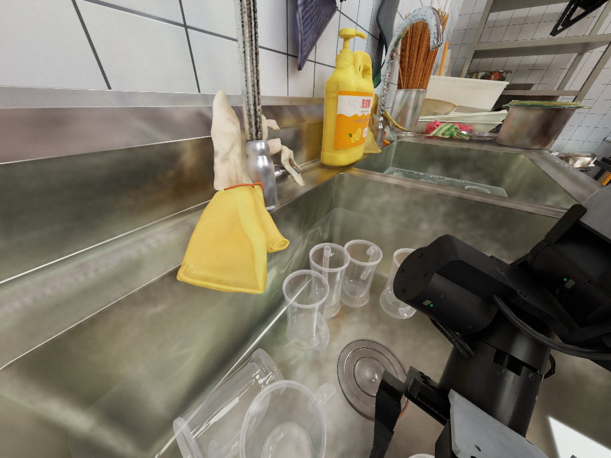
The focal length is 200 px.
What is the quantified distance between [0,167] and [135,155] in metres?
0.09

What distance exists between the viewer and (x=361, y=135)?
488mm

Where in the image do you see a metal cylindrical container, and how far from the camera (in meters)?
(517, 121), 0.702 meters

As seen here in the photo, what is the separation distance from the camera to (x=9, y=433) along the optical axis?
0.393 ft

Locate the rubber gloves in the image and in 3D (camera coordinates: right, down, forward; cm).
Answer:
[236,248], at (-7.5, 2.2, 21.9)

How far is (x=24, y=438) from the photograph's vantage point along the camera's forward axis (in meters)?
0.13

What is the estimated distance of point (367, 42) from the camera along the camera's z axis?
617mm

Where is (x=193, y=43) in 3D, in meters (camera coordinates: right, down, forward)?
(-0.141, -0.234, 0.252)

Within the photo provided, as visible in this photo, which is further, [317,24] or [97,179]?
[317,24]

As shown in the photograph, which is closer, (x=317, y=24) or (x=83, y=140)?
(x=83, y=140)

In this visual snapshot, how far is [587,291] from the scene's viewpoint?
12.9cm

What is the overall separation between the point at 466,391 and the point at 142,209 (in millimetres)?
365

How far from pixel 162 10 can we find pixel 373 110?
627 millimetres

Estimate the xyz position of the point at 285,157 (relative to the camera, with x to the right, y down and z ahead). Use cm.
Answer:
(-3.0, -10.6, 29.9)

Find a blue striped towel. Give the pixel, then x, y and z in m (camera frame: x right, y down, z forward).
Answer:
[308,37], at (0.005, -0.363, 0.379)

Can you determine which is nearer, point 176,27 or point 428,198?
point 176,27

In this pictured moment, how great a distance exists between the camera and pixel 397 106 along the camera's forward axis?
0.85 metres

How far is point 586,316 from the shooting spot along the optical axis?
127 millimetres

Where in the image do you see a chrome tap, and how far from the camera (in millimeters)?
[262,167], 268 millimeters

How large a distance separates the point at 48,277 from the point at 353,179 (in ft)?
1.53

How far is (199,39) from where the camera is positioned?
0.26 m

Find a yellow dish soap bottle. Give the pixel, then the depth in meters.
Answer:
[355, 91], 0.404 meters
